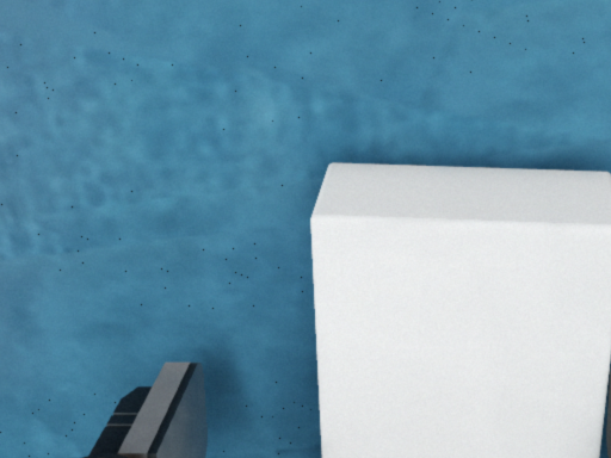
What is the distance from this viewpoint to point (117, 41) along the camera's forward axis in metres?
0.199

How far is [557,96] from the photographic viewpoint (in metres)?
0.189

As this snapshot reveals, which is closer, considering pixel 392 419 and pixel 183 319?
pixel 392 419

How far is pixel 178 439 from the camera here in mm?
191

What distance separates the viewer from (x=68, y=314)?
232 millimetres

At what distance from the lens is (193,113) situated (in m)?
0.204

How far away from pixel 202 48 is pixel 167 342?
7.0cm

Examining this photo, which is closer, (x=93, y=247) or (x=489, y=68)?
(x=489, y=68)

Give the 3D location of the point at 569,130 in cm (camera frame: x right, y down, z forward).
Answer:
(5.1, -1.9, 19.2)

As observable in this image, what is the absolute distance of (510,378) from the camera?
19.2 centimetres

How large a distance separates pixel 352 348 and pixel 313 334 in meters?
0.031

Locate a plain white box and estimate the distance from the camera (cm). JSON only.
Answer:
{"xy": [421, 414], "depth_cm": 20.0}

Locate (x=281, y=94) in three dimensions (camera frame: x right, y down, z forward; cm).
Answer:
(-0.5, -2.6, 19.9)

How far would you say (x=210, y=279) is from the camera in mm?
222

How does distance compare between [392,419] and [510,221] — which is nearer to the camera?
[510,221]

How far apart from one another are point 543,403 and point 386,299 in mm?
38

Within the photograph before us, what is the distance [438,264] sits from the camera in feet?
0.600
